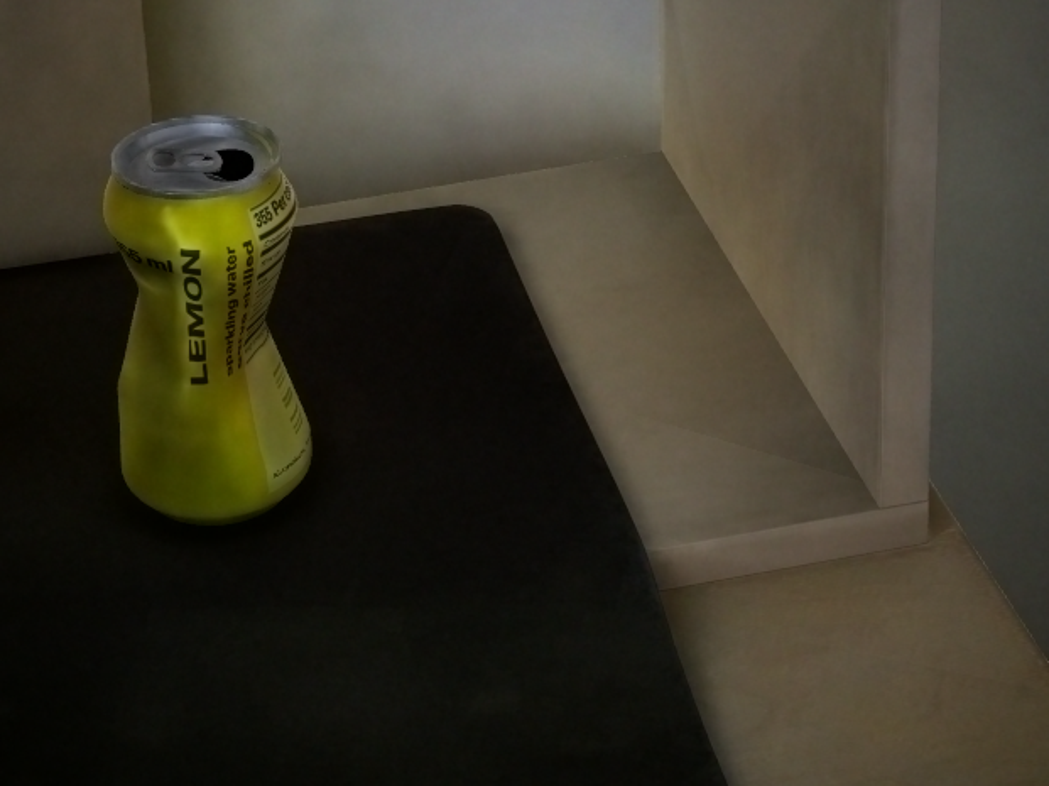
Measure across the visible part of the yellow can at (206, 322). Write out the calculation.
Real span ≈ 13.0 cm
Edge pixels: (194, 115), (219, 525)
Span in pixels = √((219 − 194)² + (525 − 115)²) = 411 px
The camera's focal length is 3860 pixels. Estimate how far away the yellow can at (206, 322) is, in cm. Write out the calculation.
Distance = focal length × real span ÷ span in pixels = 3860 × 13.0 ÷ 411 = 122.1 cm
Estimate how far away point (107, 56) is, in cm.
135.3
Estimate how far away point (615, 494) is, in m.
1.25
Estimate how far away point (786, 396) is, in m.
1.30
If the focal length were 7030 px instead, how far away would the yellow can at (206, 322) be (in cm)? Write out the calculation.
Distance = focal length × real span ÷ span in pixels = 7030 × 13.0 ÷ 411 = 222.4 cm
